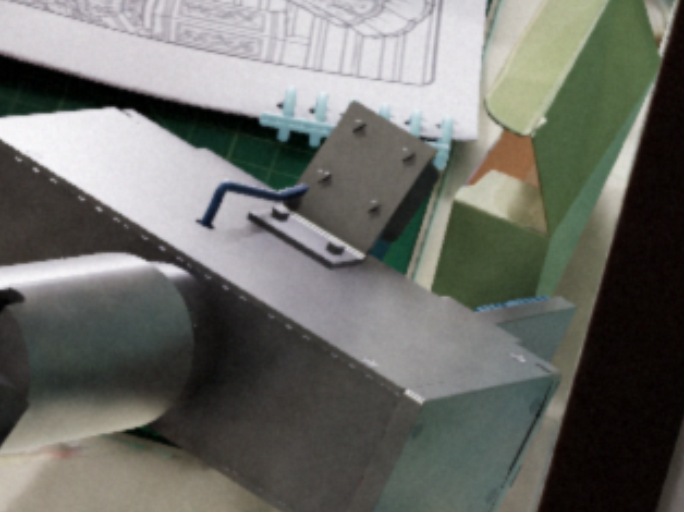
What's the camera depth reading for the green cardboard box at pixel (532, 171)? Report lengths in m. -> about 1.6 m
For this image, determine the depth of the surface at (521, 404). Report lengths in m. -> about 1.4 m
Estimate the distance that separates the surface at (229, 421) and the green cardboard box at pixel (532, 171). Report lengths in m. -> about 0.3 m
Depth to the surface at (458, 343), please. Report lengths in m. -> about 1.4 m
